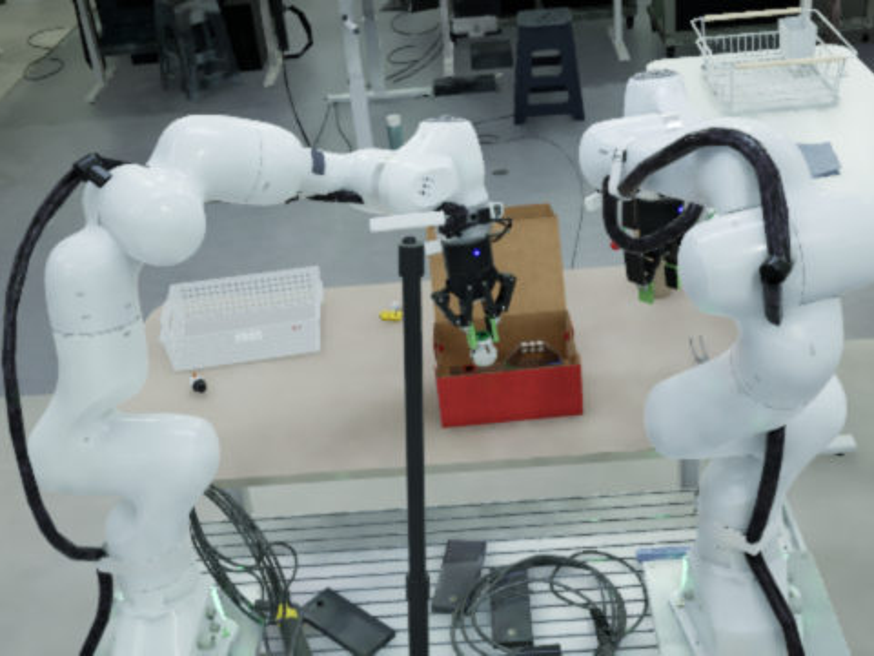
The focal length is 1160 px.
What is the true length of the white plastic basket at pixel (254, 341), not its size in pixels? 0.31m
